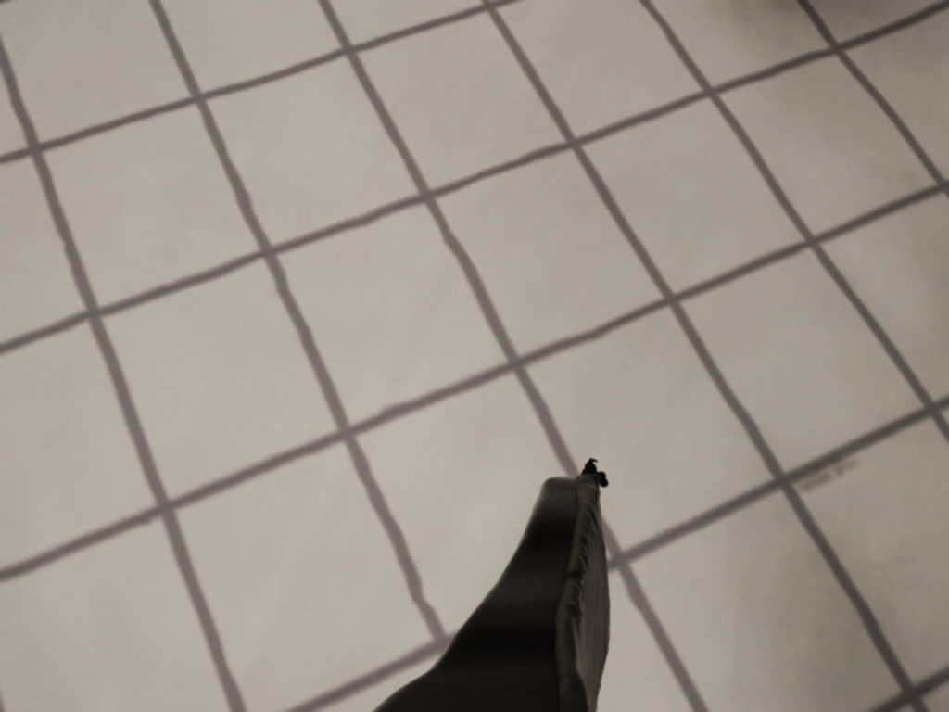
Measure how far pixel <35, 411> is from the gripper's fingertips.
Options: 0.31 m | 0.56 m | 0.18 m | 0.10 m
=> 0.18 m
In the image from the wrist camera, what shift lines the gripper up on pixel <428, 127>?
Options: right: 0.08 m, up: 0.01 m | left: 0.08 m, up: 0.01 m
=> left: 0.08 m, up: 0.01 m
Is the gripper pointing at pixel <180, 412> tightly enough, meaning within 0.05 m?
Options: Yes | No
=> No
Tell me how far into the scene pixel <428, 127> sits, measured from the camera.
Options: 0.13 m | 0.07 m | 0.25 m | 0.04 m
=> 0.25 m
What's the distance from my viewpoint to pixel <180, 412>?
Options: 0.12 m | 0.37 m | 0.65 m | 0.21 m
=> 0.21 m
